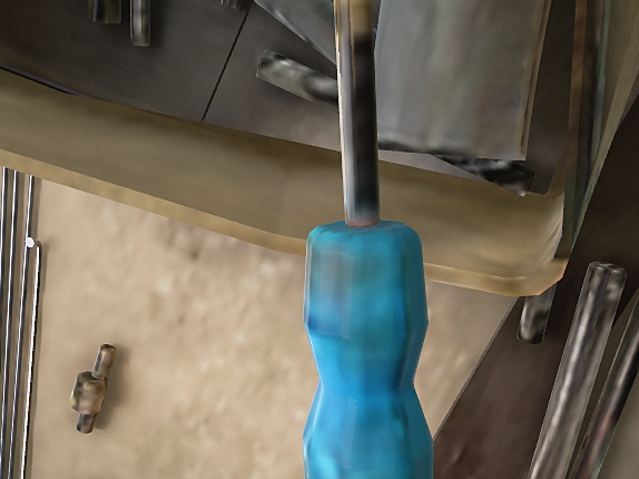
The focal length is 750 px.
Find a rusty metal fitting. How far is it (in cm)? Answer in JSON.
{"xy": [86, 391], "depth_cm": 29.9}
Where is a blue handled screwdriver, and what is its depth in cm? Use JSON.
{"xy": [369, 355], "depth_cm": 12.1}
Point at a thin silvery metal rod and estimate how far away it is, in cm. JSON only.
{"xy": [36, 303], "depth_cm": 30.2}
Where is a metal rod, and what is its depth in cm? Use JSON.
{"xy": [571, 398], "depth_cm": 28.2}
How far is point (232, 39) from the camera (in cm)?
24.5
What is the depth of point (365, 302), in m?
0.118
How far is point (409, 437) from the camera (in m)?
0.127
